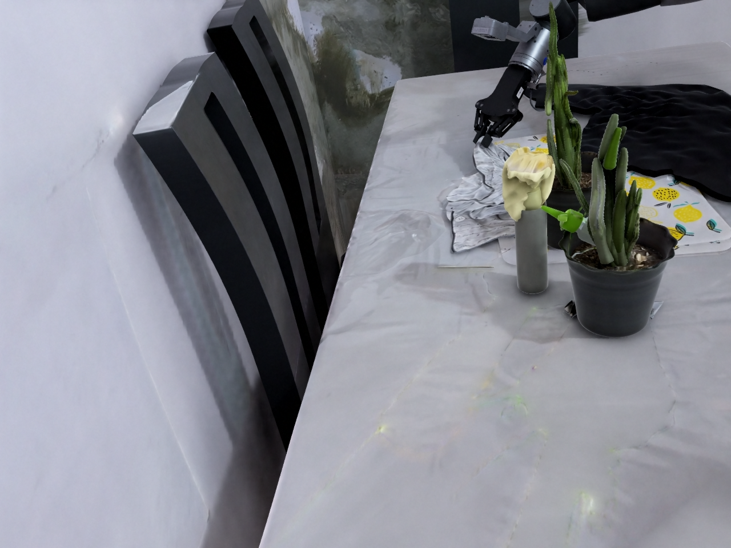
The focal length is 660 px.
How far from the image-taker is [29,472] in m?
0.480

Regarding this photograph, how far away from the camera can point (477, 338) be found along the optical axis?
0.775 metres

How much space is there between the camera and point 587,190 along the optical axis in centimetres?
82.6

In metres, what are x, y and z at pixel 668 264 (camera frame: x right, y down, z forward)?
(0.384, -0.013, 0.837)

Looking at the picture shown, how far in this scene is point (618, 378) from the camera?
0.685 meters

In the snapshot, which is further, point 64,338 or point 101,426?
point 101,426

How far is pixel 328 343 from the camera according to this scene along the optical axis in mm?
814

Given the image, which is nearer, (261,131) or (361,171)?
(261,131)

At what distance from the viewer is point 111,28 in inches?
27.96

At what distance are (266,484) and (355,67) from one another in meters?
1.503

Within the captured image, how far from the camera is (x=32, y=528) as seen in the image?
0.475 m

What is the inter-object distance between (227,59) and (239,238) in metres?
0.458

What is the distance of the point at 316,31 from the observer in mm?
2100

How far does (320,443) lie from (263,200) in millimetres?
363

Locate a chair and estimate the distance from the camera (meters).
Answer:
(243,220), 0.747 meters

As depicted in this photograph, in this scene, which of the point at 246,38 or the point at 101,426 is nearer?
the point at 101,426

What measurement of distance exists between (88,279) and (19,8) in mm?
233

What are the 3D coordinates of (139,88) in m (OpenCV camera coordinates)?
(-0.262, -0.215, 0.765)
